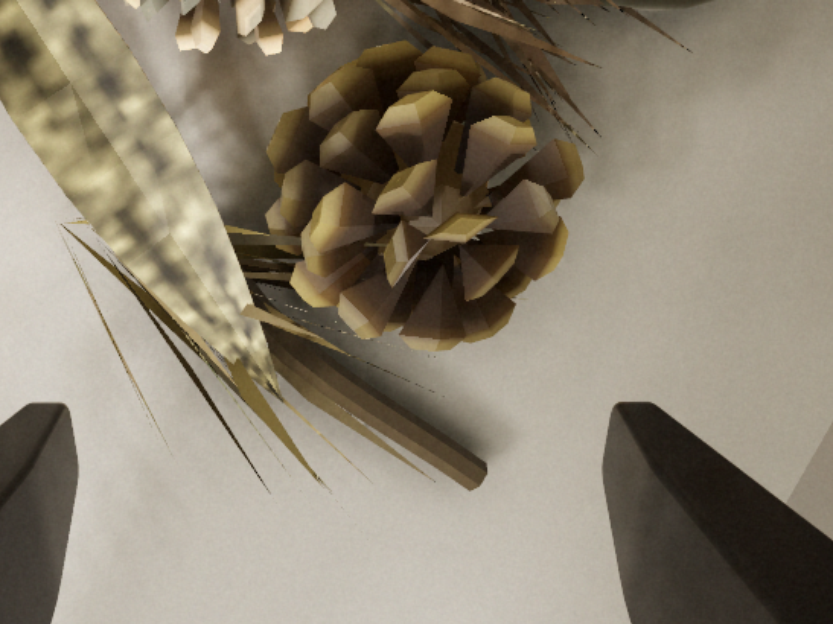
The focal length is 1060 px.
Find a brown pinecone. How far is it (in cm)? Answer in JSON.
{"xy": [418, 186], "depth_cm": 14.9}
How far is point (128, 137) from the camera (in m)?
0.15
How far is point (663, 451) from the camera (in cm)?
10.2
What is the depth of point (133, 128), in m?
0.15
